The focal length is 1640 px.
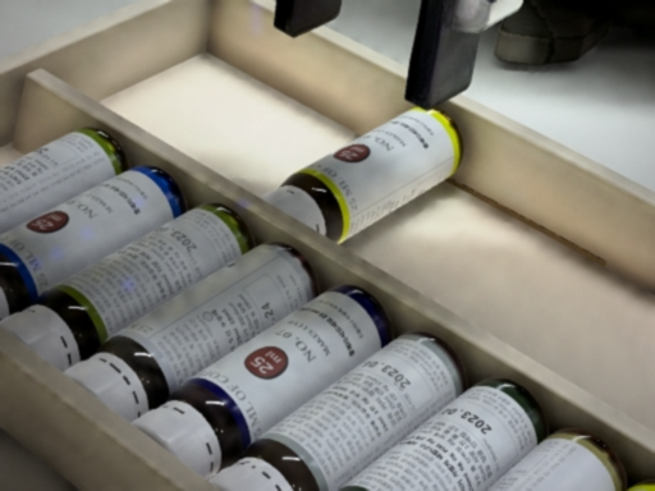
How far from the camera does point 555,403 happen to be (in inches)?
15.63

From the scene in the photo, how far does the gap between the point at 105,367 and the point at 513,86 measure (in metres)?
0.228

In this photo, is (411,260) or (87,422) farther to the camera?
(411,260)

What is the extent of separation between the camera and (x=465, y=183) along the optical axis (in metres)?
0.505

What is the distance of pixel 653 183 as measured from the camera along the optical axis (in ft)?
1.725

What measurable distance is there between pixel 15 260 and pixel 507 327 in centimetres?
13.6

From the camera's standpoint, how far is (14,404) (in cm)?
39.0

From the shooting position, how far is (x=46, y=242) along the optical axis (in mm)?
422

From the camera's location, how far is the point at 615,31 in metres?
0.605

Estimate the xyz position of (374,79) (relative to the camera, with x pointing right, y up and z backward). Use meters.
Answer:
(0.015, 0.052, -0.512)

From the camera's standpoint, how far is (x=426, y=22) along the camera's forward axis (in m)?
0.422

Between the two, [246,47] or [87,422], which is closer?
[87,422]

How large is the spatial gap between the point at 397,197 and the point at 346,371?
83 millimetres

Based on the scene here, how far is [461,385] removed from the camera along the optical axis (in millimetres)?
407

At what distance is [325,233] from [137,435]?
110mm

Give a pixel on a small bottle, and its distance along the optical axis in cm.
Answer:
(388, 161), 47.3 cm

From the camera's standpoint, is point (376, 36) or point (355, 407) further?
point (376, 36)

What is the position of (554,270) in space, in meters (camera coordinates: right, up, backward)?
(0.066, -0.007, -0.479)
